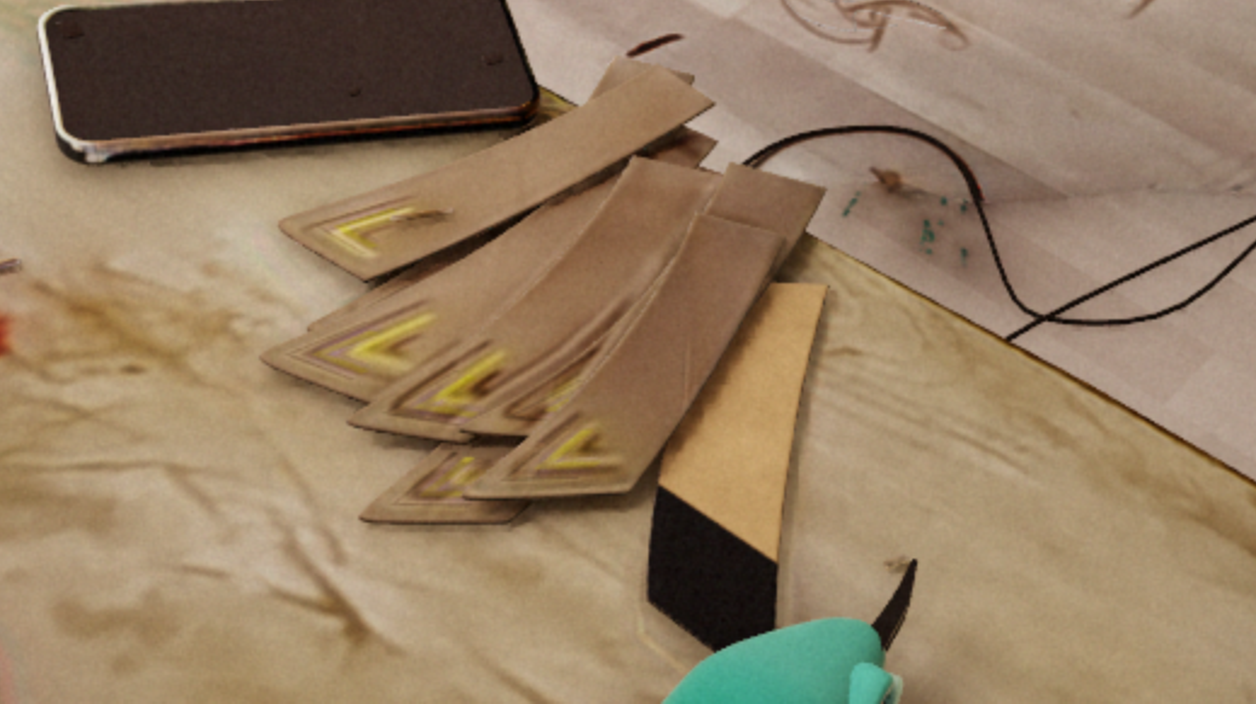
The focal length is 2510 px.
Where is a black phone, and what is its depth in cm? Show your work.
Location: (458, 54)
Edges: (46, 88), (525, 51)
Span in pixels = sqrt((525 - 46)^2 + (88 - 51)^2) = 480 px
Actual span: about 16.3 cm
Distance = focal length * actual span / span in pixels = 2510 * 16.3 / 480 = 85.2 cm
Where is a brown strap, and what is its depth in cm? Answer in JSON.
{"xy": [448, 390], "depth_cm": 75.8}
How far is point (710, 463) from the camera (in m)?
0.756
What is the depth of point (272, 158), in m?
0.837
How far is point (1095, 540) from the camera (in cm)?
75.4
